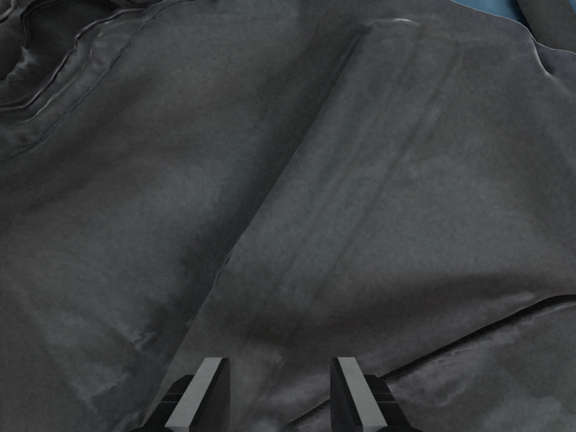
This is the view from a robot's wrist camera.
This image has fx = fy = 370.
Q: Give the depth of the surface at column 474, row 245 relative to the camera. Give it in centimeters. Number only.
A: 14.5
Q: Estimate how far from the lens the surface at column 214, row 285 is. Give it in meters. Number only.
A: 0.147
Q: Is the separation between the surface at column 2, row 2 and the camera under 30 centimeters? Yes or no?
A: Yes.
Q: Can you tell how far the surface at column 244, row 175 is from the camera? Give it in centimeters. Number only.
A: 16.2
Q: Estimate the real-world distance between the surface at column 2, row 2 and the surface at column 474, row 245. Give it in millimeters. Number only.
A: 221
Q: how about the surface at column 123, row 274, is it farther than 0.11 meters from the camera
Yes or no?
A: Yes.
